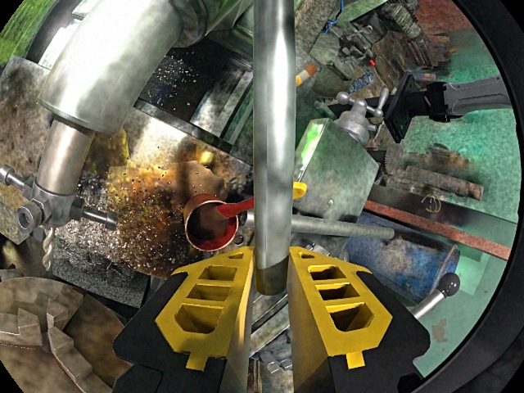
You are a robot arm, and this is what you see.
Estimate depth: the yellow handled brush at pixel (x=303, y=74). (Unit: cm) Just the number. Answer: 33.8
What move do the gripper fingers need, in their own frame, to reach the lathe tailstock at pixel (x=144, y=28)? (Unit: cm) Just the number. Positive means right and up and forward. Answer: (-7.3, +11.4, +5.2)
In which lateral direction, left or right, does the yellow handled brush at pixel (x=303, y=74) sit relative to the gripper? Answer: right
In the gripper frame, how far must I translate up or down so I'm aligned with the slide crank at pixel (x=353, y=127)? (Unit: cm) Just the number. Positive means up. Answer: +1.8
Is the slide crank further left than the gripper is? Reply YES or NO. Answer: NO
What three-part shift, in the hand's frame, reaches the tool post lever? (Unit: cm) Just the number. Positive means right and up and forward. Answer: (+17.6, -6.4, +0.7)
fingertips to the red cup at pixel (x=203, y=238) under 8 centimeters? Reply YES or NO. Answer: NO
